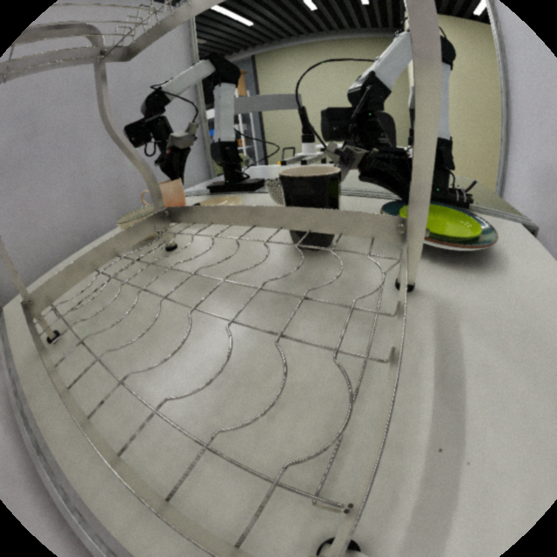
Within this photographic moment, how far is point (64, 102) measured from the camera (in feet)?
1.261

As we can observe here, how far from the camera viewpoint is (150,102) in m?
0.447

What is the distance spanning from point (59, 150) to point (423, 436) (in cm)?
92.7

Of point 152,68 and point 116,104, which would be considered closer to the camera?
point 116,104

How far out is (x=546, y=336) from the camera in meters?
0.145

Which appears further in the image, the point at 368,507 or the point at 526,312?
the point at 526,312

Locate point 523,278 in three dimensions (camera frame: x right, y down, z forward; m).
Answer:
(0.355, 0.001, 0.228)

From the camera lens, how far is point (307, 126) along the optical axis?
1.196 m

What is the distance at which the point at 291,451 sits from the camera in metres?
0.129

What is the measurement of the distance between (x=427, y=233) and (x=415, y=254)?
1.03 inches

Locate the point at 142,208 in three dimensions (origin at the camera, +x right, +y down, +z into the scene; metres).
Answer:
(-0.324, -0.167, 0.505)

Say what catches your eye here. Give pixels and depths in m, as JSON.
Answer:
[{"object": "bright green plate", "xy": [449, 228], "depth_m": 0.338}, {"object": "silver dish rack", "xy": [328, 222], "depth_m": 0.267}]

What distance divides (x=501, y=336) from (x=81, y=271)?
50.0 centimetres

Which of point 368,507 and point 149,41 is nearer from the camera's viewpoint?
point 368,507

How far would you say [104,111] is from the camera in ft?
0.732

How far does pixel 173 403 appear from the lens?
0.164 metres

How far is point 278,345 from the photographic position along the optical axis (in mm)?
143

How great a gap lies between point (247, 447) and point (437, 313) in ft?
0.696
